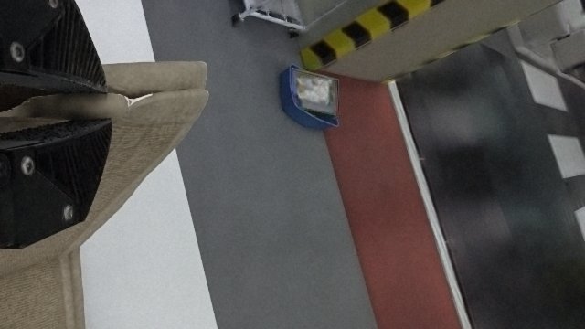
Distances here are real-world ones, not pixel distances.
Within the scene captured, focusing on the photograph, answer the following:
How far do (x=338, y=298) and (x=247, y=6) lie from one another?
48.37 inches

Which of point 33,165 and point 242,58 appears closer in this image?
point 33,165

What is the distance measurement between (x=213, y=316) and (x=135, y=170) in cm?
33.3

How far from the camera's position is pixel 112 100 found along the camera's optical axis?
194 mm

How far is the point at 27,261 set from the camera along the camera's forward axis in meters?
0.340

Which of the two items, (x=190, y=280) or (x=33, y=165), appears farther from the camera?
(x=190, y=280)

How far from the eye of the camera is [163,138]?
10.58 inches

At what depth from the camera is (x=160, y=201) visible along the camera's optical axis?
1.869ft

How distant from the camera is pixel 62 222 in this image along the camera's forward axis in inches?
5.79

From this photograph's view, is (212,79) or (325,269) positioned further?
(325,269)

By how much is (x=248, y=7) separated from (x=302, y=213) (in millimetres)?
854

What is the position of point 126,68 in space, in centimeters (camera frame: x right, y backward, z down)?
(-7.5, -23.0, -4.3)

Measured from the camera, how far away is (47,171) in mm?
139

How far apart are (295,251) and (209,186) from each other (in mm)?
450

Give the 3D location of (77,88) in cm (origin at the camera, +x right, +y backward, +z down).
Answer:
(-7.4, -17.6, -2.6)

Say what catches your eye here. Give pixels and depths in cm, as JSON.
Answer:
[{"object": "container", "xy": [302, 105], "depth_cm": 217.5}, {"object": "rack", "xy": [238, 22], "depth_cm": 206.6}]

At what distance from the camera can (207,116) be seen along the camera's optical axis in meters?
1.809

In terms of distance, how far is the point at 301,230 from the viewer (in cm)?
200.8
